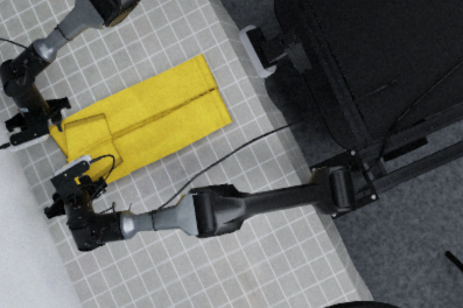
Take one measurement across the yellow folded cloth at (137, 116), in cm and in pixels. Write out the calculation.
True span ≈ 17.7 cm
Edge pixels: (124, 90), (158, 159)
Apparent span = sqrt((158 - 124)^2 + (159 - 90)^2) = 77 px
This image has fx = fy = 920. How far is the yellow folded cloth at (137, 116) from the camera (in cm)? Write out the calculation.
Distance = focal length * true span / apparent span = 920 * 17.7 / 77 = 211.5 cm
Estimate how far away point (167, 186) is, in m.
2.084
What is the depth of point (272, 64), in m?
1.524
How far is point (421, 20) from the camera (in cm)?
207.2
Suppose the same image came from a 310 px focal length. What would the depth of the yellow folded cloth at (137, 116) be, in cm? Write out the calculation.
Distance = focal length * true span / apparent span = 310 * 17.7 / 77 = 71.3 cm
